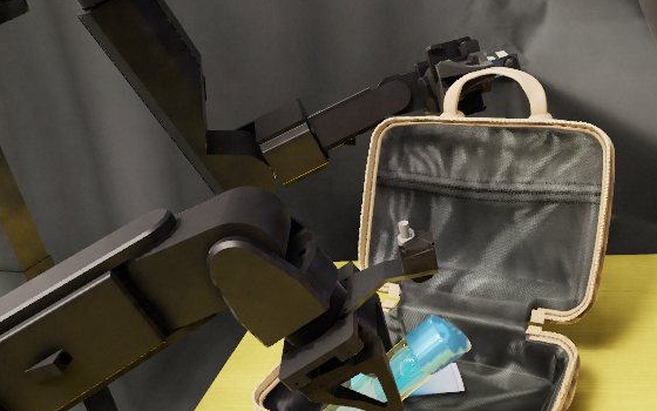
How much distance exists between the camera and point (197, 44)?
127.8cm

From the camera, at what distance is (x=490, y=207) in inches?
30.00

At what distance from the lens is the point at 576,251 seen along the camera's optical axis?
69.3 centimetres

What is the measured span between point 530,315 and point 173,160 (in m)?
0.896

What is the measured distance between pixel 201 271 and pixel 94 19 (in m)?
0.512

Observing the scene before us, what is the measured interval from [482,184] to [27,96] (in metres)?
1.068

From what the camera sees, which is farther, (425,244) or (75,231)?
(75,231)

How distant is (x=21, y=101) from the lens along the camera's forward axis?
1.443 m

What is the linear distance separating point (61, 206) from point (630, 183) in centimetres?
119.7

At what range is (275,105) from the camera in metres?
1.275

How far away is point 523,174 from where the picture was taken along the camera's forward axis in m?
0.736

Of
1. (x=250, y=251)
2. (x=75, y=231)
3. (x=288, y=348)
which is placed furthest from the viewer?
(x=75, y=231)

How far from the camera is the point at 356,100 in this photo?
3.042 ft

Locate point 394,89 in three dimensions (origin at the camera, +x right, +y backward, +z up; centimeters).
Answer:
(9.8, -92.1, 16.6)

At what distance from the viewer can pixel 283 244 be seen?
1.410ft

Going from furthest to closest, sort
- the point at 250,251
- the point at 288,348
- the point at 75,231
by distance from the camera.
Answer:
the point at 75,231 → the point at 288,348 → the point at 250,251

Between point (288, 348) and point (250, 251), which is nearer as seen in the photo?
point (250, 251)

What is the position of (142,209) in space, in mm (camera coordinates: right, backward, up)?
(-393, -1428, -12)

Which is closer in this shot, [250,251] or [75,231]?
[250,251]

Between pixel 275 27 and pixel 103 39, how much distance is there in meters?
0.437

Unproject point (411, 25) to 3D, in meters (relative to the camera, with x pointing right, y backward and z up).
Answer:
(0.150, -1.143, 0.320)

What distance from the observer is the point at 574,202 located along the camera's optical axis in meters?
0.699

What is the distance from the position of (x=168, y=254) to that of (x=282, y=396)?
0.345 m
